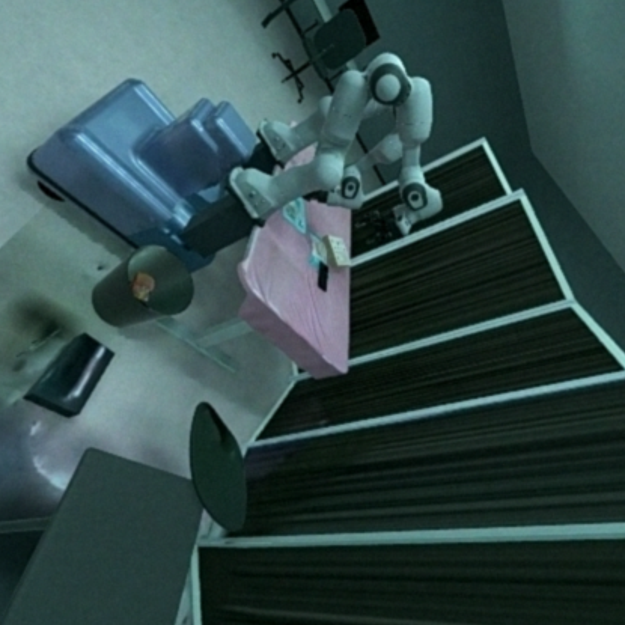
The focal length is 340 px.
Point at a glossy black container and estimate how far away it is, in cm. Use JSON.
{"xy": [68, 390], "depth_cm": 118.0}
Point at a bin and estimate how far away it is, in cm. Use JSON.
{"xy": [145, 277], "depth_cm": 144.0}
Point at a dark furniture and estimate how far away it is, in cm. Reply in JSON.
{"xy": [113, 559], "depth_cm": 84.1}
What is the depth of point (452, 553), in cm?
93.8
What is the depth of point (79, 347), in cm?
125.4
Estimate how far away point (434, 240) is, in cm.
212.1
